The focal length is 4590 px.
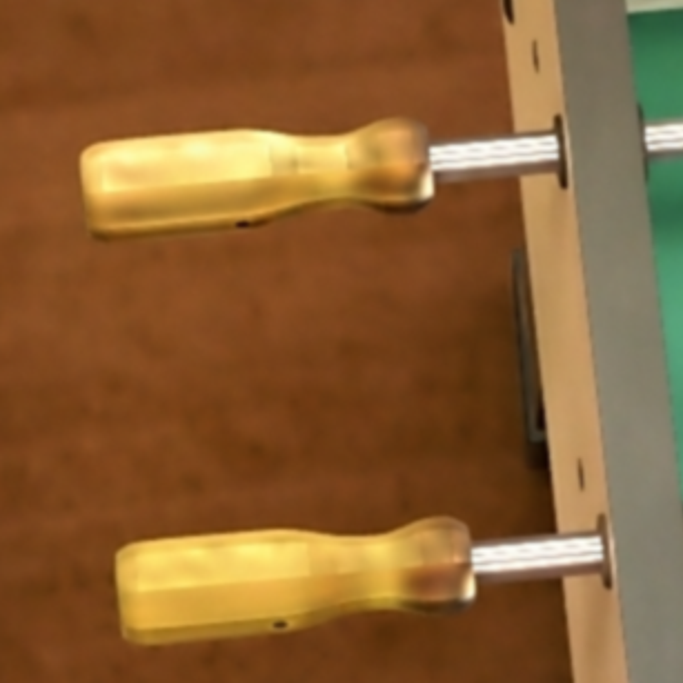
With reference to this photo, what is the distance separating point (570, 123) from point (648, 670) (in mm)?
200

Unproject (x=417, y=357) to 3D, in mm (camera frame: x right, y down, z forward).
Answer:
(41, 9, 2504)

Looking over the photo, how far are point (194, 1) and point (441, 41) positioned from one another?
0.139m

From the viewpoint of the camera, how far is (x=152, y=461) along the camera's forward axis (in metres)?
2.490

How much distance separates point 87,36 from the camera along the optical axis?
2.550m

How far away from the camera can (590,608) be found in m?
1.748

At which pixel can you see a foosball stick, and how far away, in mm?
(401, 174), 1657 mm

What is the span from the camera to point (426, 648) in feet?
8.083

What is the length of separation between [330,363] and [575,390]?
78.2cm

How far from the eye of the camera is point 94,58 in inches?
100.28

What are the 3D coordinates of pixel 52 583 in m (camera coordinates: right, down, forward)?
(-0.156, 0.131, 2.473)

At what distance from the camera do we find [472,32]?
2.551m

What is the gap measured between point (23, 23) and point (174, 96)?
0.095 m

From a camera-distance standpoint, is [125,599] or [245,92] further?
[245,92]

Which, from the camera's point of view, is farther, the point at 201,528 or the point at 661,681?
the point at 201,528

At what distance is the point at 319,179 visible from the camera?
1.660 meters

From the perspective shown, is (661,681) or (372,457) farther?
(372,457)

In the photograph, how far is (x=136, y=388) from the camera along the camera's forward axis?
2500 millimetres
